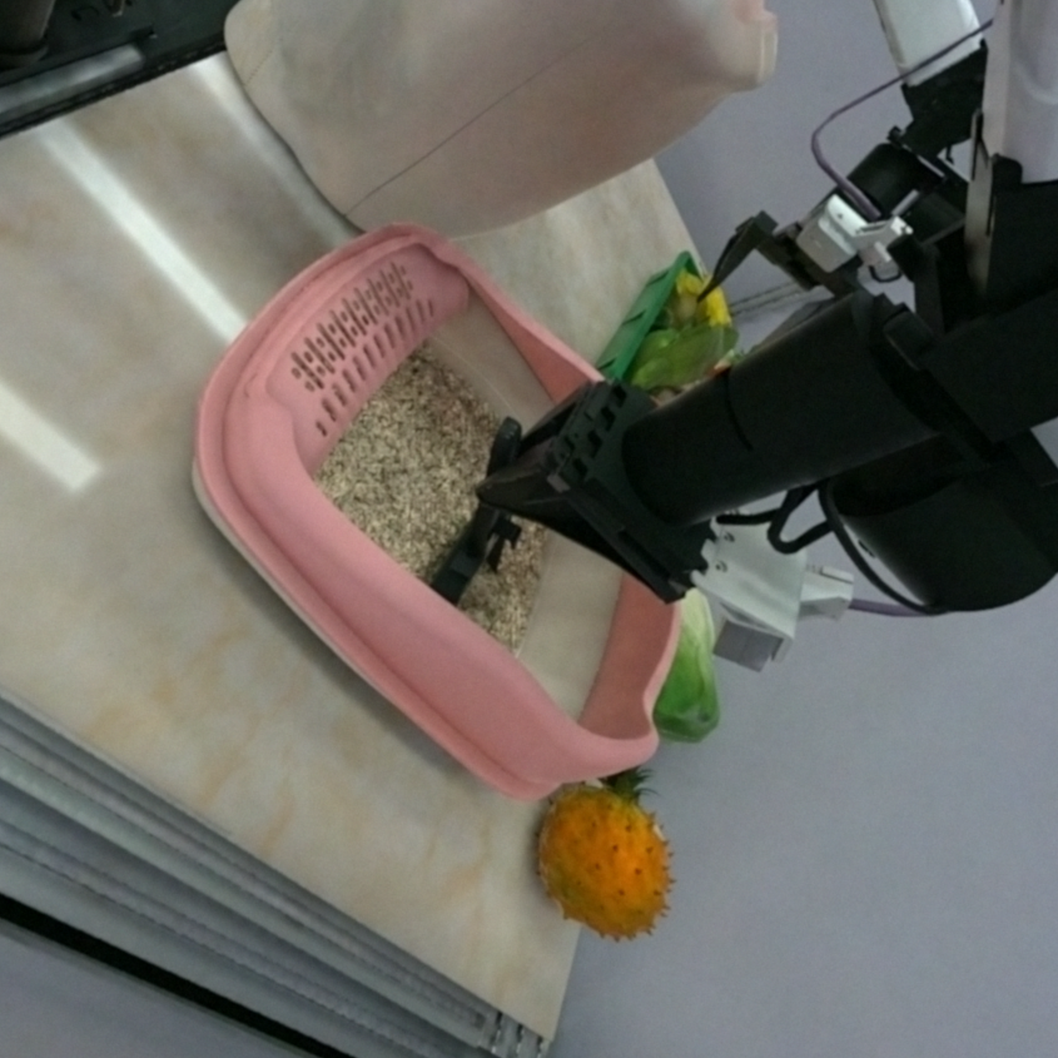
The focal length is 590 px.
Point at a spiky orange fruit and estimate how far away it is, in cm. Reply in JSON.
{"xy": [586, 837], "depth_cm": 45.6}
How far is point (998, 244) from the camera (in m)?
0.149
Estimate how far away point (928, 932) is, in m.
0.420
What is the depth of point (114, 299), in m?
0.342
